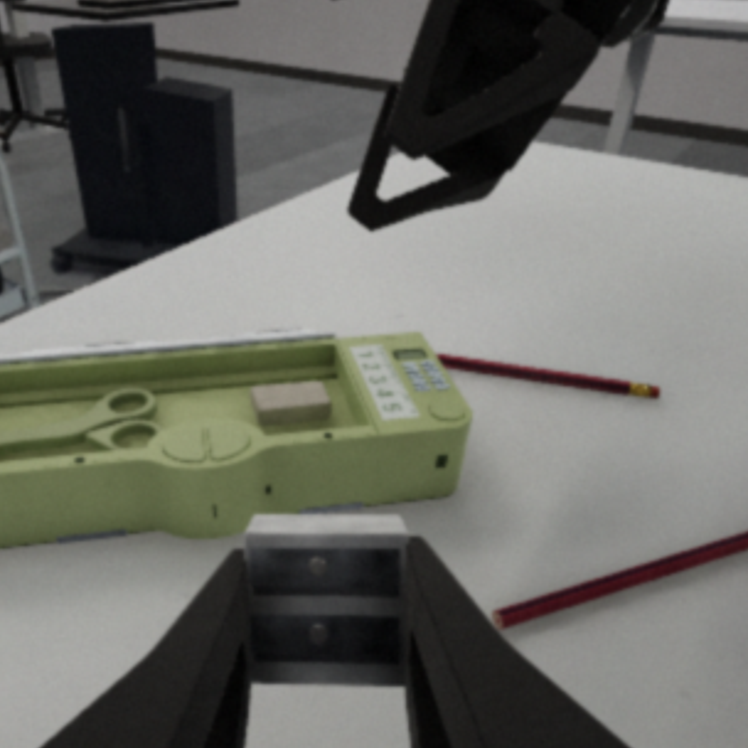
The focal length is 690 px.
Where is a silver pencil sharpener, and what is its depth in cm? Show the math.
Location: (340, 626)
Edges: (326, 514), (326, 684)
Size in pixels = 684 - 514 = 170 px
Actual size ≈ 2.6 cm
Distance from the camera = focal length * actual size / size in pixels = 690 * 2.6 / 170 = 10.6 cm
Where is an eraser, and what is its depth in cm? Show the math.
Location: (291, 407)
Edges: (253, 406), (329, 400)
Size in pixels = sqrt((329 - 253)^2 + (406 - 400)^2) = 76 px
Actual size ≈ 3.8 cm
Distance from the camera = focal length * actual size / size in pixels = 690 * 3.8 / 76 = 34.5 cm
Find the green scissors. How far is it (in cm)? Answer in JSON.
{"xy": [107, 434], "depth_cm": 32.7}
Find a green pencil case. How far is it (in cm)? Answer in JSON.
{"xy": [370, 380], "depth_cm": 34.7}
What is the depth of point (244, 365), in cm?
37.6
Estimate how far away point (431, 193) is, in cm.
30.5
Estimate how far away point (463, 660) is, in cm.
7.3
